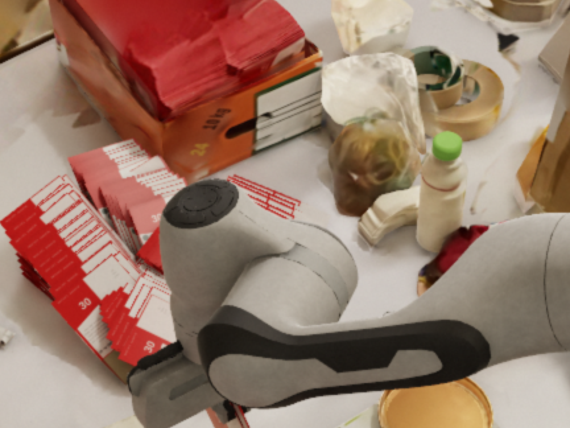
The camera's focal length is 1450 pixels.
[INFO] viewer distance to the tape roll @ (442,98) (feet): 7
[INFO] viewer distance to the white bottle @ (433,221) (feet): 7
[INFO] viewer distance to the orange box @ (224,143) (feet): 7
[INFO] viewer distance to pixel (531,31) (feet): 8
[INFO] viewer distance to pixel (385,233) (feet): 7
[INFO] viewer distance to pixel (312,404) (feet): 6
